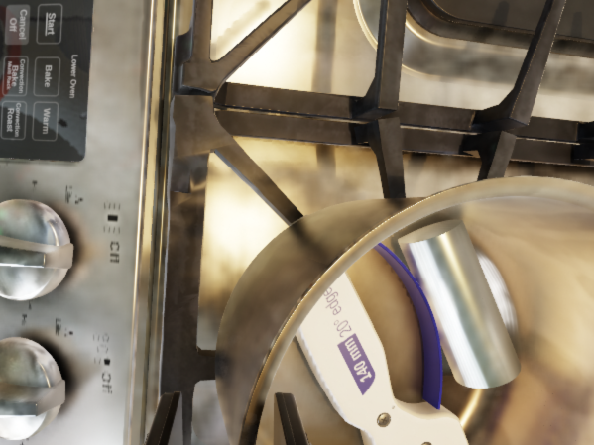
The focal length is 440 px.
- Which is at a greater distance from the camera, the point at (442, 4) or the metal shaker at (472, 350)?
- The point at (442, 4)
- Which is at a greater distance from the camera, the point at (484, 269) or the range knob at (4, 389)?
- The point at (484, 269)
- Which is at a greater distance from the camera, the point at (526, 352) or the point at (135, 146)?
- The point at (526, 352)
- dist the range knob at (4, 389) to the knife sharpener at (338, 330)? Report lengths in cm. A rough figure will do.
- Approximately 16 cm
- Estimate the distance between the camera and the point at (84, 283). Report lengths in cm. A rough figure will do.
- Approximately 21 cm
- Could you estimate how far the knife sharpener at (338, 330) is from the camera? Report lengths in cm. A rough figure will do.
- Approximately 21 cm
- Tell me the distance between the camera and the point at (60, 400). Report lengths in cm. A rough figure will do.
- Approximately 21 cm
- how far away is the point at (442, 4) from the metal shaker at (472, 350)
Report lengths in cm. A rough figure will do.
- Approximately 21 cm
